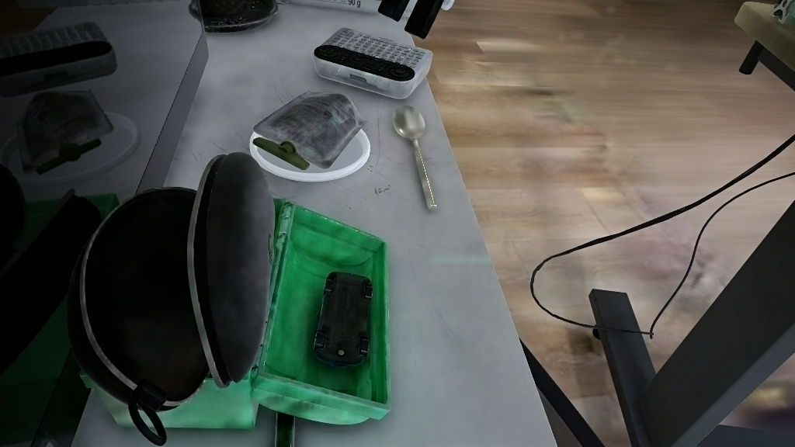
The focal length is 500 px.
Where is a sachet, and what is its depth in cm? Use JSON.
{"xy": [314, 124], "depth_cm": 47.7}
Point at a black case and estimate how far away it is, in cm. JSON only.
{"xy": [179, 296], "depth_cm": 29.0}
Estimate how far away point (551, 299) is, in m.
1.221
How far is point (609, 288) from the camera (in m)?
1.271
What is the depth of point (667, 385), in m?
0.824
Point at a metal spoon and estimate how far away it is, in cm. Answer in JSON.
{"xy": [402, 116], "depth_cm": 55.7}
